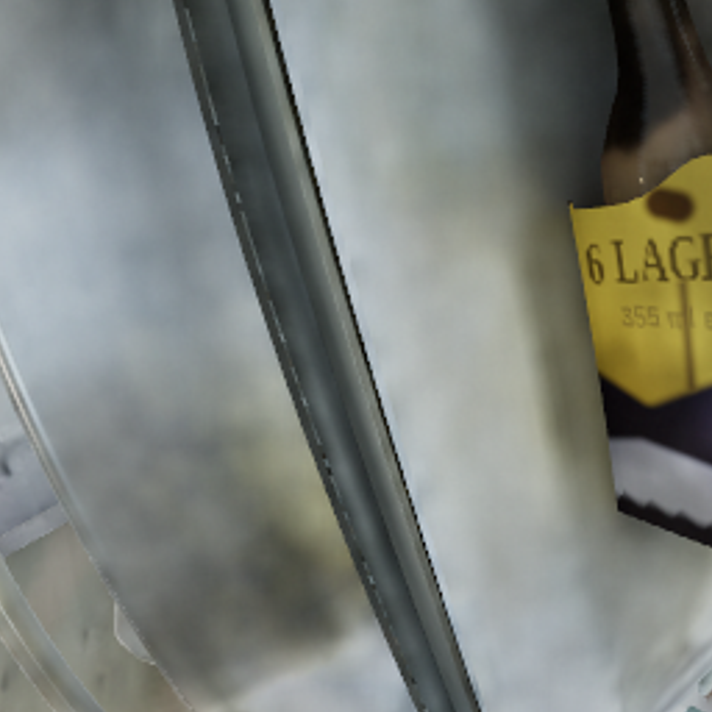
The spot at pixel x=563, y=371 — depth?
Around 0.225 m.

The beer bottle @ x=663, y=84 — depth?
Around 0.179 m.

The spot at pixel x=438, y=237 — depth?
Around 0.201 m.

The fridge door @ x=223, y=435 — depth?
Around 0.212 m.

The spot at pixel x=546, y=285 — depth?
Around 0.217 m.

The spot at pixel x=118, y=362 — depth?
Around 0.194 m.

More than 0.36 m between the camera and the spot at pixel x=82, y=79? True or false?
False.

